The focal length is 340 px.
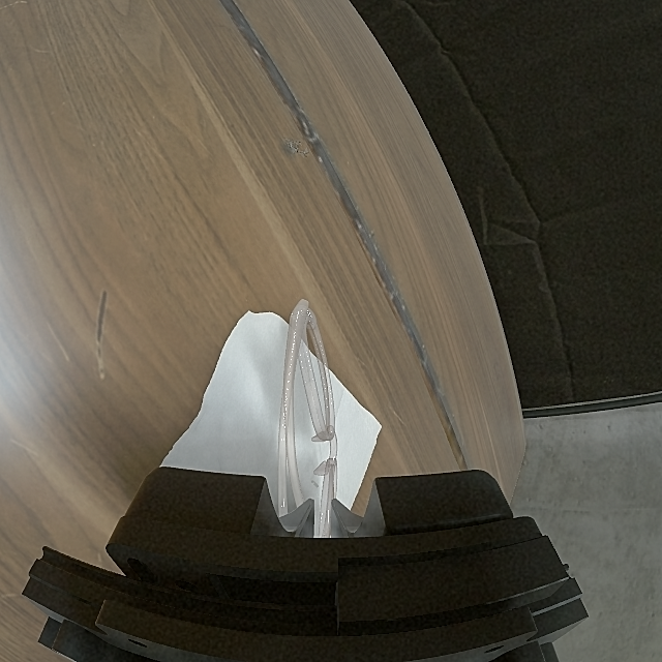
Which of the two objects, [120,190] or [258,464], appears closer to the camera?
[120,190]

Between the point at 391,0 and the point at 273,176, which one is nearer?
the point at 273,176

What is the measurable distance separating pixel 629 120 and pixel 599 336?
1.162 ft

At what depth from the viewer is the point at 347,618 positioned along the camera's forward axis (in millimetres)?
27

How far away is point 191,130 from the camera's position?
15.9cm

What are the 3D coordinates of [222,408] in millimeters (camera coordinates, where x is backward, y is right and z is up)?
(-160, -54, -39)

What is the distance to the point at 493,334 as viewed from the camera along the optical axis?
47.3 cm

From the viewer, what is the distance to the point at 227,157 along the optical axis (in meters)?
0.176

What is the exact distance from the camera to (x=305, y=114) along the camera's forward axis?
0.749ft

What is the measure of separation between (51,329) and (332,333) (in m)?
0.166

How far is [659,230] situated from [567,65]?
25.9 cm

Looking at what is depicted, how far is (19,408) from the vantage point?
0.301ft

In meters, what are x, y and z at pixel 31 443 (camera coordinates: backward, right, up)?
(-0.093, -0.122, -0.046)

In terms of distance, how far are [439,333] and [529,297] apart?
0.903 ft

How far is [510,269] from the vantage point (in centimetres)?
48.4

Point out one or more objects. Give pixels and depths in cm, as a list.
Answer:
- clear glasses (312, 353): 14.1 cm

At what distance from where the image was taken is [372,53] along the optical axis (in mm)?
332

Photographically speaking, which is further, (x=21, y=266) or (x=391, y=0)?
(x=391, y=0)
